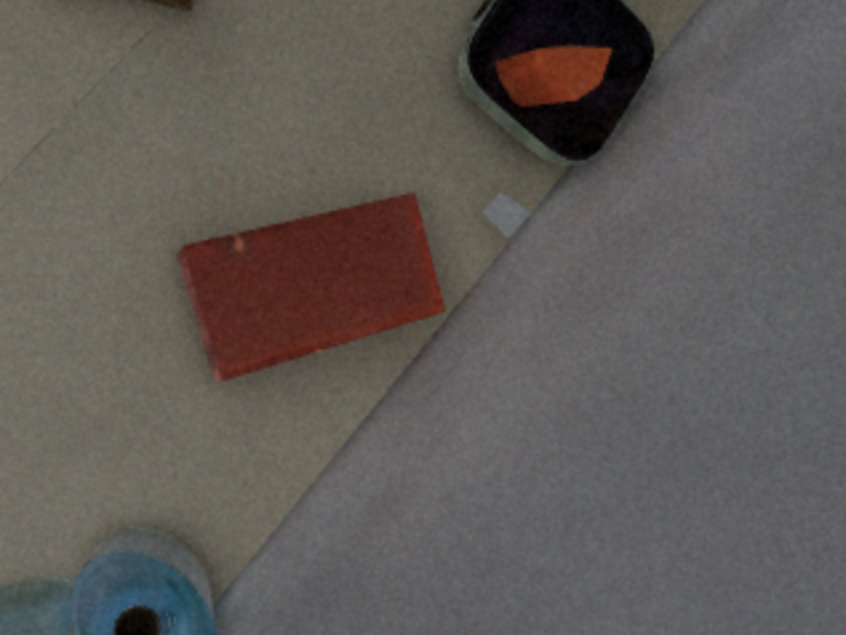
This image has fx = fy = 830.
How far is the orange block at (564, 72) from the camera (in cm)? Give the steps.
Actual size ≈ 10.0 cm
Edges: (502, 82), (605, 67)
Size in pixels = √((605 − 502)² + (82 − 67)²) = 104 px
Distance = focal length × actual size / size in pixels = 830 × 10.0 / 104 = 79.8 cm
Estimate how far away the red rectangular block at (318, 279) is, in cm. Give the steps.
Actual size ≈ 23.4 cm
Edges: (194, 315), (429, 249)
Size in pixels = √((429 − 194)² + (315 − 249)²) = 244 px
Distance = focal length × actual size / size in pixels = 830 × 23.4 / 244 = 79.6 cm
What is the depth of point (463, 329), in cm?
80.6
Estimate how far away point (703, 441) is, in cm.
41.3
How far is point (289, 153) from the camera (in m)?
0.817
